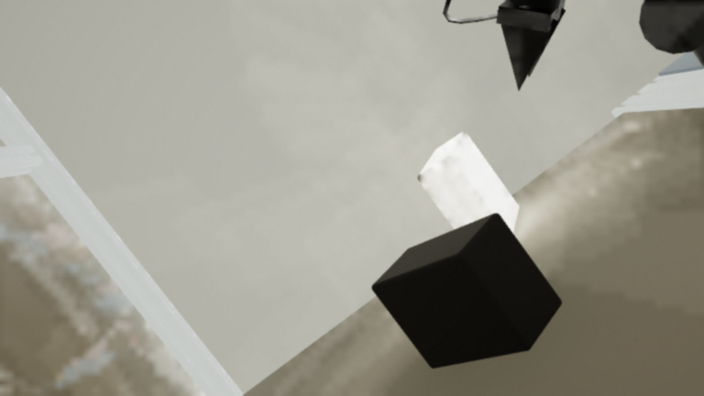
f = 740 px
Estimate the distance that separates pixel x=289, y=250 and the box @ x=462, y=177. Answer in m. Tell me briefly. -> Somewhere around 0.351 m.
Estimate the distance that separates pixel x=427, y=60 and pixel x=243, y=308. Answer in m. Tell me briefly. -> Somewhere around 0.463 m.
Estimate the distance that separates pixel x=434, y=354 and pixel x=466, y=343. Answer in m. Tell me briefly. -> Somewhere around 0.047 m.
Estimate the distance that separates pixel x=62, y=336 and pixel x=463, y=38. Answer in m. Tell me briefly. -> Somewhere around 0.682 m.
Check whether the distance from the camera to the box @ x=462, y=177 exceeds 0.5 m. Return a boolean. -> true
